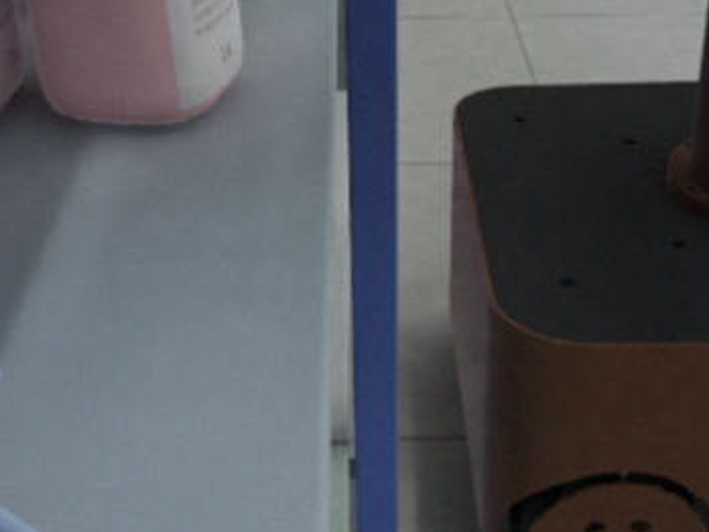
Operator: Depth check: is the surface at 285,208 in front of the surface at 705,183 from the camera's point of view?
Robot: Yes.
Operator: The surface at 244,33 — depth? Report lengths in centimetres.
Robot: In camera coordinates, the surface at 244,33 has a depth of 61.5 centimeters.
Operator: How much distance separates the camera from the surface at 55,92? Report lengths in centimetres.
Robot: Seen from the camera, the surface at 55,92 lies at a depth of 52.0 centimeters.
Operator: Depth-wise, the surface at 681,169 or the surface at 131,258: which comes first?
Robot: In the depth comparison of the surface at 681,169 and the surface at 131,258, the closer one is the surface at 131,258.
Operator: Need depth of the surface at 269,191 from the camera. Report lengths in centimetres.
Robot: From the lens, the surface at 269,191 is about 46.5 centimeters away.
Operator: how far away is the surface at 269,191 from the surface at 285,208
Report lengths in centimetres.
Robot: Straight-line distance, the surface at 285,208 to the surface at 269,191: 1.5 centimeters.
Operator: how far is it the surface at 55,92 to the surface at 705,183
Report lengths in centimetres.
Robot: The distance separating the surface at 55,92 and the surface at 705,183 is roughly 63.8 centimeters.
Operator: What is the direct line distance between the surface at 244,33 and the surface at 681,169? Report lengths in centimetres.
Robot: The Euclidean distance from the surface at 244,33 to the surface at 681,169 measures 54.4 centimeters.
